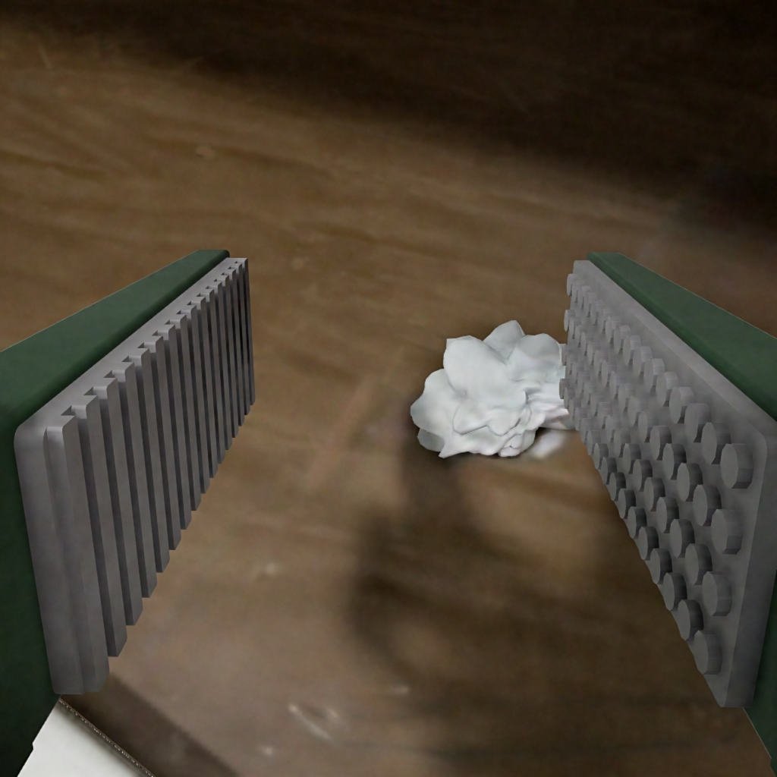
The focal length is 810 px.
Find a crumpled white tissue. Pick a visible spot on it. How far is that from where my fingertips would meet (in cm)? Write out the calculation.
Where the fingertips would meet: pixel (406, 331), depth: about 12.0 cm
Crumpled white tissue: pixel (472, 385), depth: about 22.5 cm
Ahead = object depth - fingertip depth = 22.5 - 12.0 = 10.5 cm
Right of the fingertips: about 2.1 cm
Down from the fingertips: about 0.7 cm
Straight-line distance = sqrt(ahead^2 + right^2 + down^2) = sqrt(10.5^2 + 2.1^2 + 0.7^2) = 10.7 cm
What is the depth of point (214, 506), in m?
0.233
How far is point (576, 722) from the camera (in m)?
0.212
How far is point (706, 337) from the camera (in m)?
0.073
